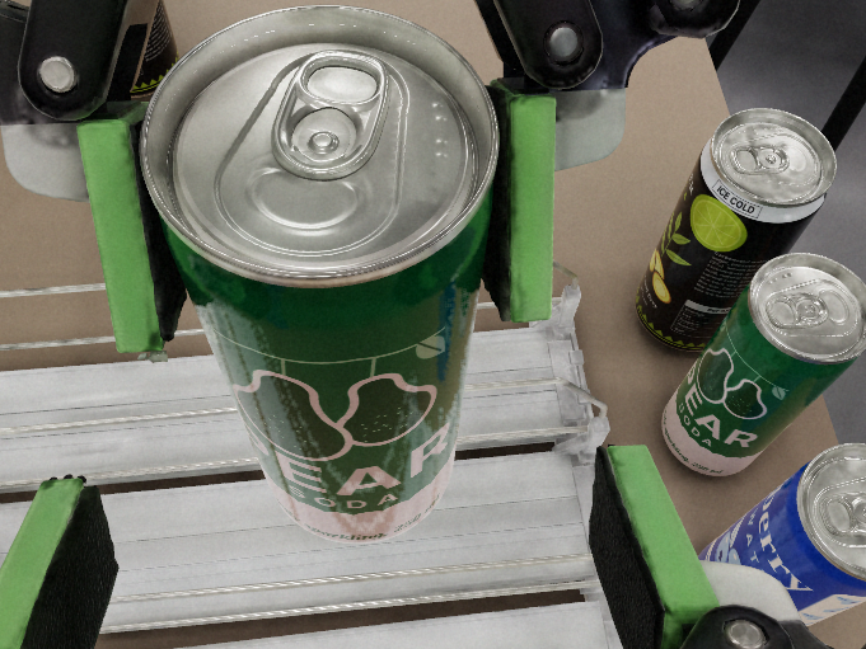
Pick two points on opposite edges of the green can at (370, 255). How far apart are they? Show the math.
True size ~ 4.9 cm
Endpoints: (202, 326), (491, 205)
Size in the image = sqrt((491 - 202)**2 + (326 - 205)**2) = 313 px
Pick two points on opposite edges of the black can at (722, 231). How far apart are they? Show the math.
True size ~ 13.4 cm
Endpoints: (650, 333), (803, 119)
Size in the image = sqrt((803 - 650)**2 + (333 - 119)**2) = 263 px
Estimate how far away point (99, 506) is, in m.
0.138
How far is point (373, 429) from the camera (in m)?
0.157
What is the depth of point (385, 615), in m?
0.411
